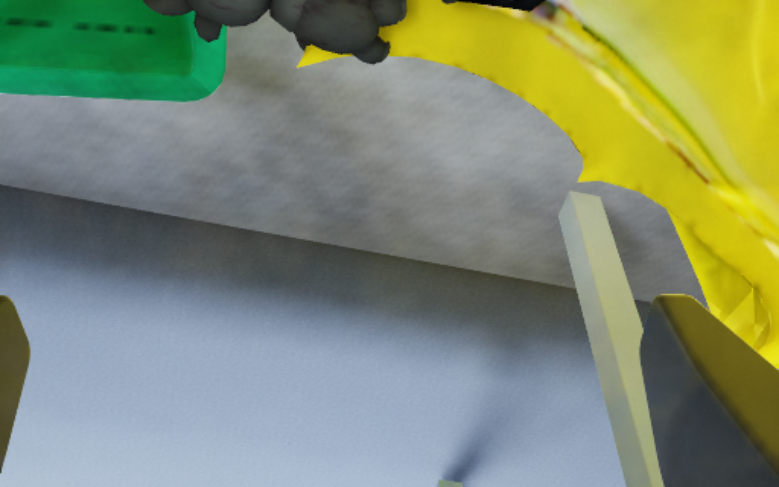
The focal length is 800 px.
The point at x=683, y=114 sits 467 mm from the camera.
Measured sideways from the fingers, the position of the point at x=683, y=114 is 179 mm to the right.
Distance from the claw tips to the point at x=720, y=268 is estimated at 411 mm.
